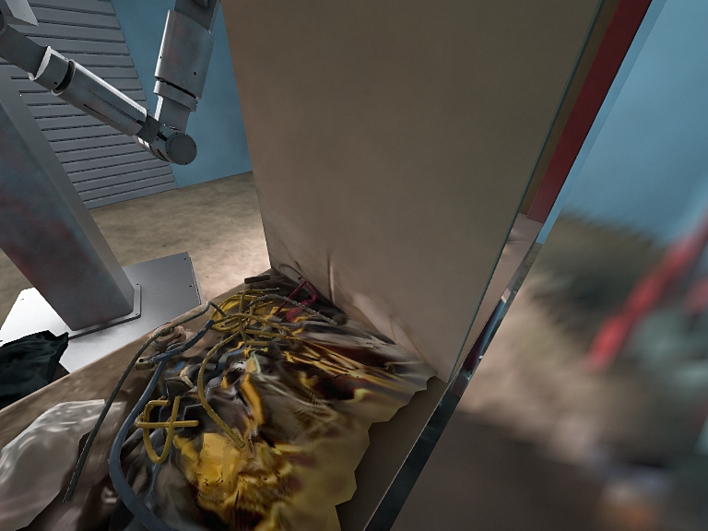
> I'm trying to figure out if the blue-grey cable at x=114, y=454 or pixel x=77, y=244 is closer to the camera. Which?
blue-grey cable at x=114, y=454
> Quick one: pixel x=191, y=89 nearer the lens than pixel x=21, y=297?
Yes
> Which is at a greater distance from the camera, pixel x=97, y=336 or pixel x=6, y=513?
pixel x=97, y=336
